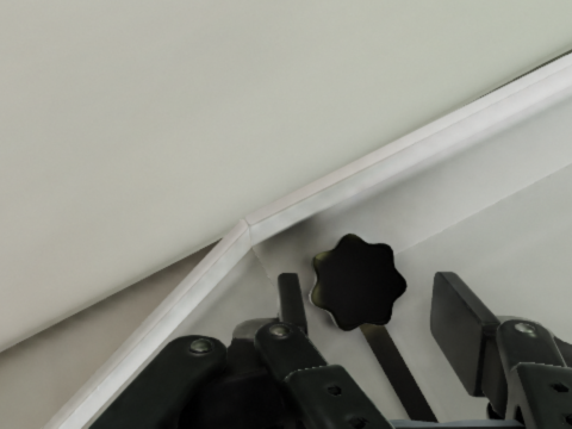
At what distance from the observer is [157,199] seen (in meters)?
0.17

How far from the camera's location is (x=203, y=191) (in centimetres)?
17.4

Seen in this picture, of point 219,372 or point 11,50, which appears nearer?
point 219,372

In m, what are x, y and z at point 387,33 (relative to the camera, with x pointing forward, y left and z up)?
(0.185, -0.036, 0.065)

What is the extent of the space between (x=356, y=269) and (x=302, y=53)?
0.257 feet

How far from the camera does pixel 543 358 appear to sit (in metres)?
0.11

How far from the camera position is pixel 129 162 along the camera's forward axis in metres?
0.17

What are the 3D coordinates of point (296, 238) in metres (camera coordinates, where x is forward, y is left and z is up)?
(0.187, -0.004, -0.009)

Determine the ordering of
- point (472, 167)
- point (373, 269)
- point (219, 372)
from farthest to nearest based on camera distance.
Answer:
point (472, 167)
point (373, 269)
point (219, 372)

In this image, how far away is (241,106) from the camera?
17.9cm

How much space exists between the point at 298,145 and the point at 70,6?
95mm

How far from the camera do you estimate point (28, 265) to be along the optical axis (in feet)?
0.55

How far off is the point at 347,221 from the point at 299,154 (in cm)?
3.1

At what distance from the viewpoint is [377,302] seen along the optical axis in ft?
0.56

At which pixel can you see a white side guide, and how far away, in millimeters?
(552, 111), 200 millimeters

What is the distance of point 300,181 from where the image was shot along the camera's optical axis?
0.18 meters

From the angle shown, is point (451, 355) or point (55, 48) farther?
point (55, 48)

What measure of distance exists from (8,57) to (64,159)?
42mm
